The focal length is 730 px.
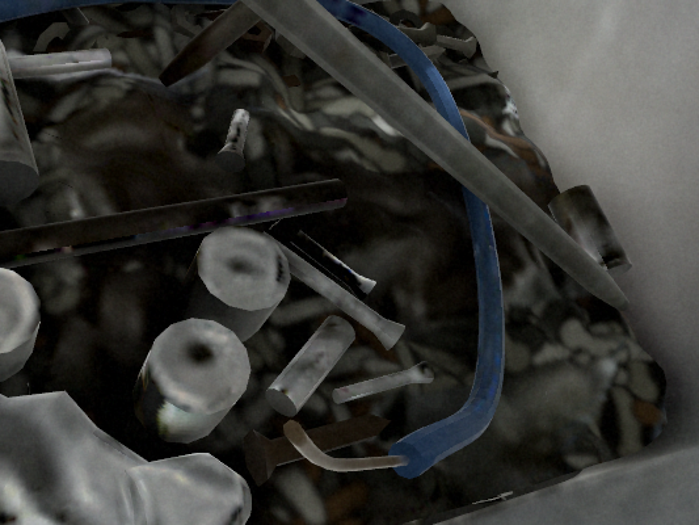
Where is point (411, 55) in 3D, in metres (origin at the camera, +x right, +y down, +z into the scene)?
(0.014, -0.047, 0.167)

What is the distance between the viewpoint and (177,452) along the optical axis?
0.105 m

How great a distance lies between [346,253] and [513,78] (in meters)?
0.081

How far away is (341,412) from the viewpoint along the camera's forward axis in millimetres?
122

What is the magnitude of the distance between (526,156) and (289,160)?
62 mm

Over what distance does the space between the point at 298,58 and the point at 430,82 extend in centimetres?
3.1

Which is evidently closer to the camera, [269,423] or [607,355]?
[269,423]

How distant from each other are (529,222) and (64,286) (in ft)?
0.246

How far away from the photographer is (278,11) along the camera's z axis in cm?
7.8

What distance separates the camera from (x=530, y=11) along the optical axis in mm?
185

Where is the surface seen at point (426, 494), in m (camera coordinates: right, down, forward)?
(0.013, 0.038, 0.119)

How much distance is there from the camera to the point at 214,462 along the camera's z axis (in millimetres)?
93

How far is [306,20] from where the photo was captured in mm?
80

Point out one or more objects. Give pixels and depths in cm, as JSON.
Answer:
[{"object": "rusty bolt", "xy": [277, 452], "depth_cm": 10.7}, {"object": "blue cable", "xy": [417, 461], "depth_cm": 8.4}, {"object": "grey screw", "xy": [333, 293], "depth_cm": 12.7}]

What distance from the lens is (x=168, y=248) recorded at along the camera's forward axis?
12.4cm

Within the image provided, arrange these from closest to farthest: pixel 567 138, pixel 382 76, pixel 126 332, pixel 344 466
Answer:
pixel 344 466
pixel 382 76
pixel 126 332
pixel 567 138

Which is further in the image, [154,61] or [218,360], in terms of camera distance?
[154,61]

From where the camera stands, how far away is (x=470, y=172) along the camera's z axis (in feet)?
0.352
